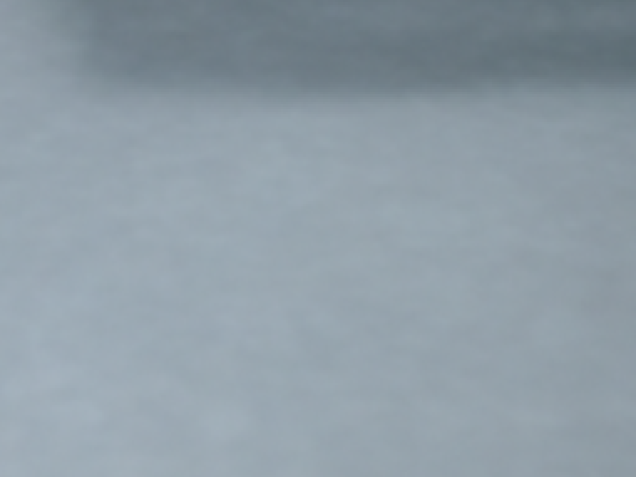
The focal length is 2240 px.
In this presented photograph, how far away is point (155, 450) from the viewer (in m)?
0.288

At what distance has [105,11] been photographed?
399 mm

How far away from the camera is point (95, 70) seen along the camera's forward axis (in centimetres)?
37.9

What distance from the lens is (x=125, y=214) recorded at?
1.112 ft

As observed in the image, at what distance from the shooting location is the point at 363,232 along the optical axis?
0.337 m

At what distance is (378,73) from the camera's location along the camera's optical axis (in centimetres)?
38.2

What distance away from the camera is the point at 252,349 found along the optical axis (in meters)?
0.309

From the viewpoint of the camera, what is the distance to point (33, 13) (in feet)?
1.304

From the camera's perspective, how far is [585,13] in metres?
0.404

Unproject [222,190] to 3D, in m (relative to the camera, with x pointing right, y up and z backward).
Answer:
(-0.015, 0.007, -0.347)
